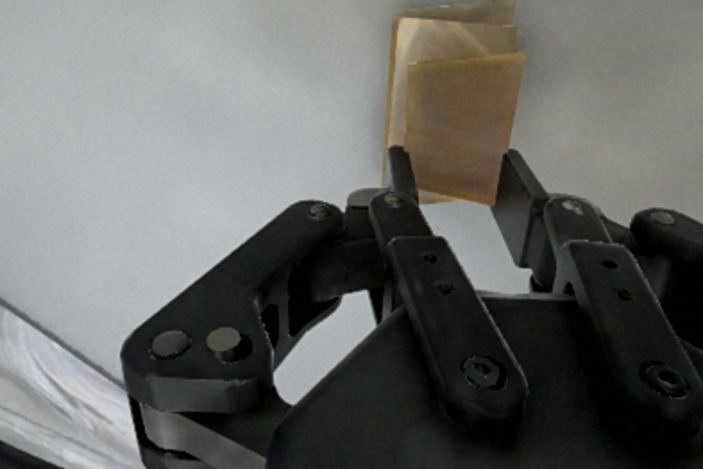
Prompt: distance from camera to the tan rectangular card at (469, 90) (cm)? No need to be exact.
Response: 15 cm

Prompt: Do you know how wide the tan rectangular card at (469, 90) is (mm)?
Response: 33 mm

